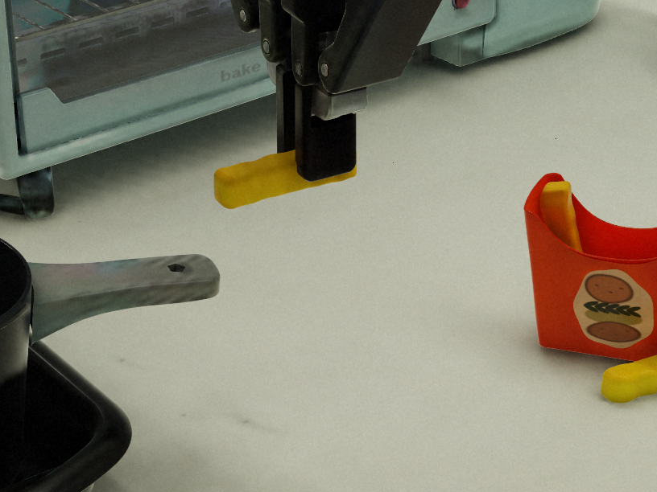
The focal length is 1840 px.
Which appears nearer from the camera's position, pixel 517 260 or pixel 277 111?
pixel 277 111

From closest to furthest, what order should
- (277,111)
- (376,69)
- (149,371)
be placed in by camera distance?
(376,69)
(277,111)
(149,371)

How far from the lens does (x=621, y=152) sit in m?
0.947

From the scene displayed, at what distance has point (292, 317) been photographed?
0.800 meters

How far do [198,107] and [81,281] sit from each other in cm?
25.8

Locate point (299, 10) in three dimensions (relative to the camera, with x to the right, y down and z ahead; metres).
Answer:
(-0.010, -0.078, 0.612)

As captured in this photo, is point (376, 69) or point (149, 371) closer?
point (376, 69)

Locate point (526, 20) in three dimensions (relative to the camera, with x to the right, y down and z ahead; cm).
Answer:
(11.3, -12.9, 105.3)

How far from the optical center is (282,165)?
65.1cm

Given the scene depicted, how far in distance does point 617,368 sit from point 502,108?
29.2cm

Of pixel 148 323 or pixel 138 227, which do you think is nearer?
pixel 148 323

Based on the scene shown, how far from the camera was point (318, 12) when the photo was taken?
0.615 m

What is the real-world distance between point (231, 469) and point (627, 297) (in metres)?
0.176

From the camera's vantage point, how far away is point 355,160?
2.159 ft

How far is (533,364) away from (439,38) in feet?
1.086

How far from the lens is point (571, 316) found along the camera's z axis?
758 millimetres

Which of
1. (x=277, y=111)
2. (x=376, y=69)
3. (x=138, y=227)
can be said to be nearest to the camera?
(x=376, y=69)

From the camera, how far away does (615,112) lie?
993 mm

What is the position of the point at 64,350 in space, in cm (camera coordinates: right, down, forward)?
(-11.2, 4.4, 77.9)

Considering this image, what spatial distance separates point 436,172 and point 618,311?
201mm

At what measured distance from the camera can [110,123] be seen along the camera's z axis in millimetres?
888

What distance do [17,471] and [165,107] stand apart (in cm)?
28.0

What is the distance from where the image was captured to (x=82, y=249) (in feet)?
2.823
